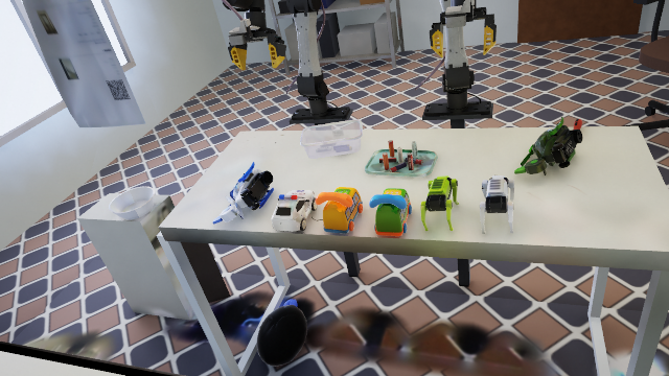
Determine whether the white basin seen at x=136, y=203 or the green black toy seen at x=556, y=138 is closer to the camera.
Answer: the green black toy
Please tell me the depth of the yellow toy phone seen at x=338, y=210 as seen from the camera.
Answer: 105 cm
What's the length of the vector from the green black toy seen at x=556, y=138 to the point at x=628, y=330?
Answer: 88 cm
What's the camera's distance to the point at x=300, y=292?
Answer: 201 cm
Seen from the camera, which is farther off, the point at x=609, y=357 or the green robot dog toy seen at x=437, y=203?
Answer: the point at x=609, y=357
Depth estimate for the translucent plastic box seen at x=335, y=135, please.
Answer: 147 cm
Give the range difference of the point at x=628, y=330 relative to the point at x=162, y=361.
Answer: -25 cm
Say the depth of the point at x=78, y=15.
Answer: 94 cm
